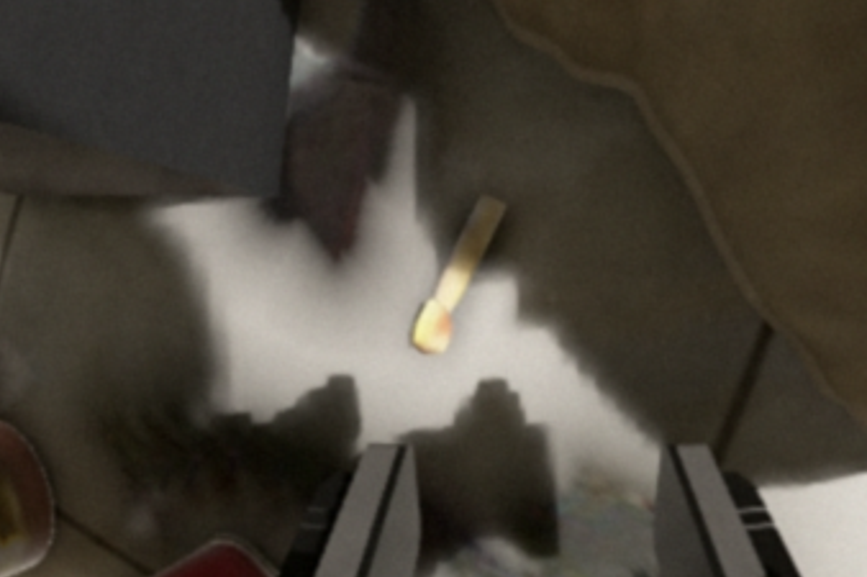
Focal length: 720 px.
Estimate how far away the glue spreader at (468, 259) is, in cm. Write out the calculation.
Physical span ~ 5.5 cm
Edges: (422, 353), (498, 200)
Span in pixels = sqrt((498 - 422)**2 + (353 - 200)**2) = 171 px
Distance = focal length * physical span / span in pixels = 720 * 5.5 / 171 = 23.2 cm
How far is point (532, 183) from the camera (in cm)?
23.8
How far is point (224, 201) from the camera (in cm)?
25.1
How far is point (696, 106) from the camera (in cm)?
17.4
